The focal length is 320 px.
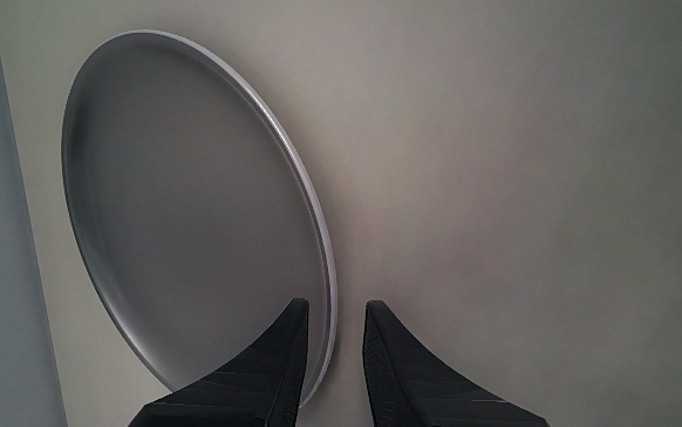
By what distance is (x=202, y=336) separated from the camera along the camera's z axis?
19.1 centimetres

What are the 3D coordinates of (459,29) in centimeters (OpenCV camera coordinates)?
(3.3, -5.0, 8.9)

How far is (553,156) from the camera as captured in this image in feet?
0.283

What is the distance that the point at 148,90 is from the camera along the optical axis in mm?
156

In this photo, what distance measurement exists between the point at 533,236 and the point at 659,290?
0.030 m

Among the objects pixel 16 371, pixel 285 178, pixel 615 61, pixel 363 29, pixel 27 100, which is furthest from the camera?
pixel 16 371

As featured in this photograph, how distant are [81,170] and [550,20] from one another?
244 mm

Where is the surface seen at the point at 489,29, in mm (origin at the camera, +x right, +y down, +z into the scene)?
(39, -49, 86)

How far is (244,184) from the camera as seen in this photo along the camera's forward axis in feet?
0.468

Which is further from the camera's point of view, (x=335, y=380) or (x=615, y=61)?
(x=335, y=380)

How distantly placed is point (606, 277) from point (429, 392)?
6.2cm

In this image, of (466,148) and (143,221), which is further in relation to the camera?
(143,221)

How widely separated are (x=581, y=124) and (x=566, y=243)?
0.103 feet

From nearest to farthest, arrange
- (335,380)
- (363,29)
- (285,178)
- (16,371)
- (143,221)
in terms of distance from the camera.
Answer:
1. (363,29)
2. (285,178)
3. (335,380)
4. (143,221)
5. (16,371)

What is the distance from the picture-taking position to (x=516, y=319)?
101 millimetres

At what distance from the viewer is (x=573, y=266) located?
0.090 m

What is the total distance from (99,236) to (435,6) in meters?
0.237

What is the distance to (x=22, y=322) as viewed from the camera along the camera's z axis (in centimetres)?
31.4

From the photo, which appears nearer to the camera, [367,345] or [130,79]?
[367,345]

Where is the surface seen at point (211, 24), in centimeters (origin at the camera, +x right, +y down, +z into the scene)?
(-5.3, -7.7, 13.0)

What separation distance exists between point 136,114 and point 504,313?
192mm

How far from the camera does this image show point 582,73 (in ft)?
0.260

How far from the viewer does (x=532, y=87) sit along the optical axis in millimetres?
85
